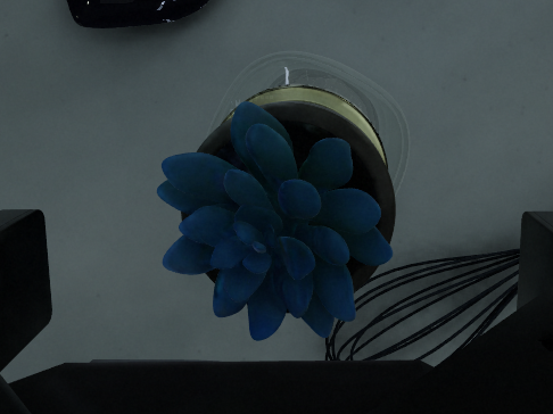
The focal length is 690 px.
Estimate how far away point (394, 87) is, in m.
0.408
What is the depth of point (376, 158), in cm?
18.9
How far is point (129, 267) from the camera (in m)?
0.433
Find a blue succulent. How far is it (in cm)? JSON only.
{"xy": [310, 230], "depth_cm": 17.7}
